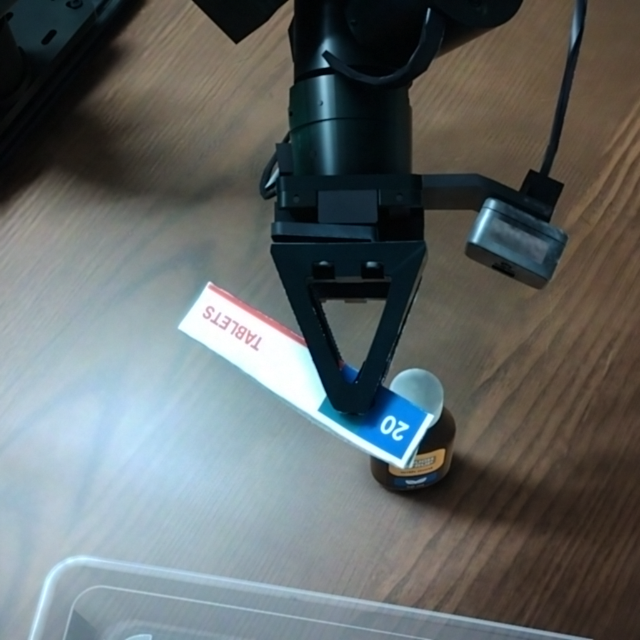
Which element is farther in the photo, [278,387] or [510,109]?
[510,109]

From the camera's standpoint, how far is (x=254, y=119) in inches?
34.58

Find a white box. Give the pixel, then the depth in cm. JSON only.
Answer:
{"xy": [260, 354], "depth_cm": 51.6}

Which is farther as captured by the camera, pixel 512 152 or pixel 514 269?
pixel 512 152

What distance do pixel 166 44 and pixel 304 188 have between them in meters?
0.464

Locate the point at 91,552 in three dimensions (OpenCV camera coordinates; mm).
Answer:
(-142, 144, 720)

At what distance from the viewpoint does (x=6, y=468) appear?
749 millimetres

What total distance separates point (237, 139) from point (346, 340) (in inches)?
7.43

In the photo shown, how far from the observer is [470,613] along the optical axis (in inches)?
27.30

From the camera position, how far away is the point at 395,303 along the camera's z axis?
49.7cm

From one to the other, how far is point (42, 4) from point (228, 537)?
1.435ft

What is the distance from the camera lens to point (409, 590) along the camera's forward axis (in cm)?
70.1

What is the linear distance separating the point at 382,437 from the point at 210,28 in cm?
51.6

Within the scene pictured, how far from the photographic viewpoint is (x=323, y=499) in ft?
2.399

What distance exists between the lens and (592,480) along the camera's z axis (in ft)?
2.397

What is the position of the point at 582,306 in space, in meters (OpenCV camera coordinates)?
(0.179, -0.009, 0.791)

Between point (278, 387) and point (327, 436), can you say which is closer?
point (278, 387)

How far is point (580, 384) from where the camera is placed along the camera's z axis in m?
0.763
